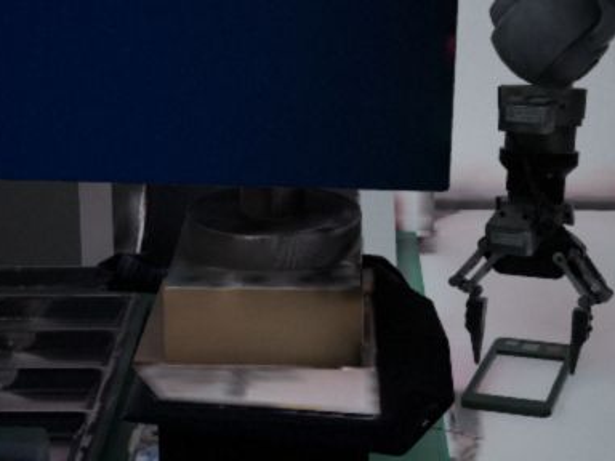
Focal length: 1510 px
Distance from camera: which is greater, the spot at (325, 122) or the spot at (548, 82)?
Answer:
spot at (548, 82)
Q: distance between the spot at (335, 253) and the spot at (167, 351) (m)? Just the number.
Answer:
0.078
Next, the distance between the spot at (511, 175) and the spot at (548, 82). (in m) Just the number.
Answer:
0.086
Work out how far the spot at (335, 253) is from the camera's viewpoint. (in m) Just the number.
Answer:
0.606
The spot at (167, 351) or the spot at (511, 175), which one's closer?
Answer:
spot at (167, 351)
distance camera the spot at (244, 98)
(in m) Just the number.
Answer:
0.541
